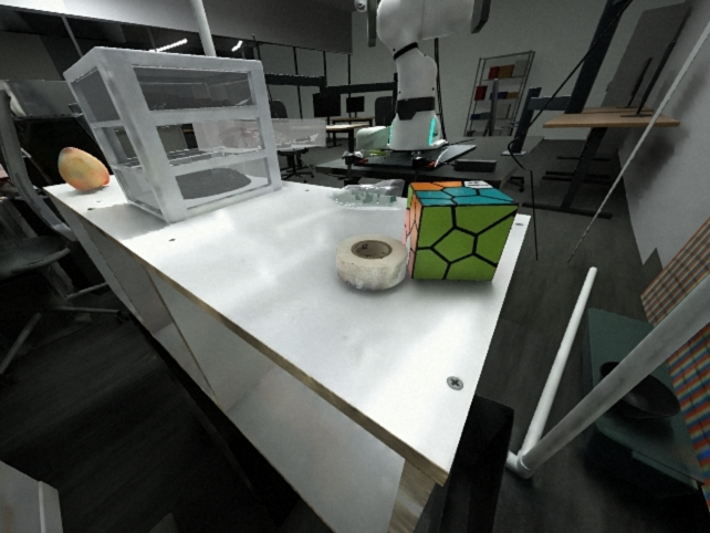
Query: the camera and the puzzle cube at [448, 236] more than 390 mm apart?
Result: no
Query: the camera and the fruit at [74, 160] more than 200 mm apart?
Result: yes
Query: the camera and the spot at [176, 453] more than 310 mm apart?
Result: yes
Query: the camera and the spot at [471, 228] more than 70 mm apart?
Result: yes
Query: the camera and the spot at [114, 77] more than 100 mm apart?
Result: yes
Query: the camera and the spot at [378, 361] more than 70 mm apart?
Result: yes
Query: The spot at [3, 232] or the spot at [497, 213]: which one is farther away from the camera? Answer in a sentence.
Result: The spot at [3, 232] is further away.
